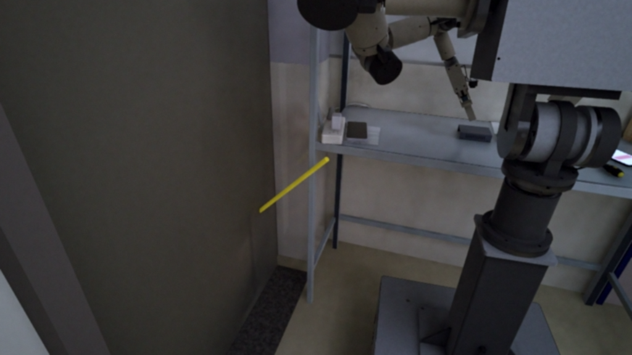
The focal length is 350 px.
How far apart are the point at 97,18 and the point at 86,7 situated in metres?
0.022

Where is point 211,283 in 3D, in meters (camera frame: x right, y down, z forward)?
(-0.312, 0.318, 1.044)

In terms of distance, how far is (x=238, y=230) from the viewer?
116.3 cm

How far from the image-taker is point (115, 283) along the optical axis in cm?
67.7

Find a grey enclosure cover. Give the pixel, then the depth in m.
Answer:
(482,132), 1.120 m

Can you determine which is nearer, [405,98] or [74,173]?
[74,173]

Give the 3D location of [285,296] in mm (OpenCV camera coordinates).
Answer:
(-128, 496, 1461)

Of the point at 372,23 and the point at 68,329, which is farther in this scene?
the point at 372,23

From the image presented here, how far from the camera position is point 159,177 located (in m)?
0.748

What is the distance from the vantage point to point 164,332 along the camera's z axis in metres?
0.857

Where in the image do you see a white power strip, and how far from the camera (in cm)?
[337, 139], 106.8 cm

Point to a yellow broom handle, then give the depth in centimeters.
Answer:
(272,201), 123.6 centimeters

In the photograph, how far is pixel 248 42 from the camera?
3.344 ft

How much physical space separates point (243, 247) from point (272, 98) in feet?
1.825

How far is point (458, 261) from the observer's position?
64.52 inches

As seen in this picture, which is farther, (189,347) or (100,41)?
(189,347)

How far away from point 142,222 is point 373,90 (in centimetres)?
96.8

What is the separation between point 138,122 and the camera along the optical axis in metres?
0.665

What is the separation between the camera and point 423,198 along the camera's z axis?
5.052 ft

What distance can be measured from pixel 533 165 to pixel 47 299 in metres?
0.828
